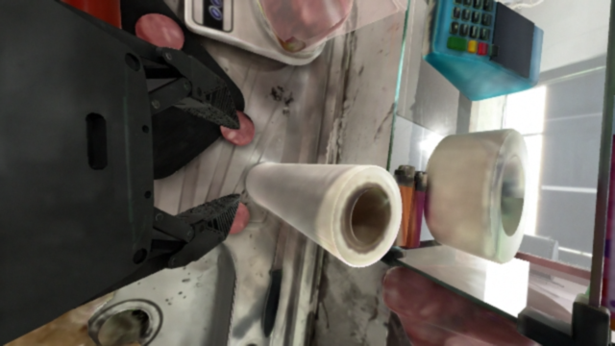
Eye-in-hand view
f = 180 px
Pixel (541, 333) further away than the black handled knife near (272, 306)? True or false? False.
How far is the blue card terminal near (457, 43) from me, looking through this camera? 18.7 centimetres.
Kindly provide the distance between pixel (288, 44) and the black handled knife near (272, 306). 38.7 centimetres.
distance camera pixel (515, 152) 19.4 centimetres.
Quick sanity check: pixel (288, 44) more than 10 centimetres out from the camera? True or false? True.
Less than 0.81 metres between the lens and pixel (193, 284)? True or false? True.
